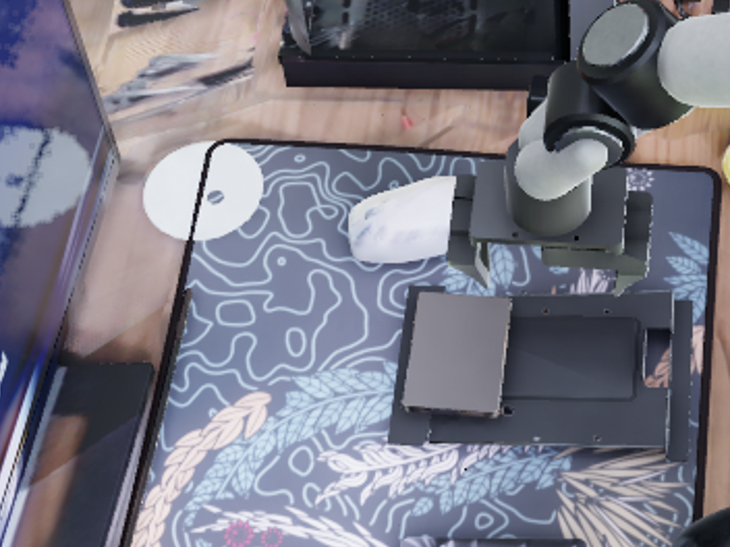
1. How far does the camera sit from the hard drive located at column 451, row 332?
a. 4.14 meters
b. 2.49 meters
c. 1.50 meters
c.
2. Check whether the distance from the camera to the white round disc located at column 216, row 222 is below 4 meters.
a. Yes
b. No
a.
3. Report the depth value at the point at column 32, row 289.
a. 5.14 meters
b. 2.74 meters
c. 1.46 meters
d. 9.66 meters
c.
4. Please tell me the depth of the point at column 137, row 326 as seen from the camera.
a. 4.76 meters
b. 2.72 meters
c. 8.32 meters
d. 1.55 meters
d.
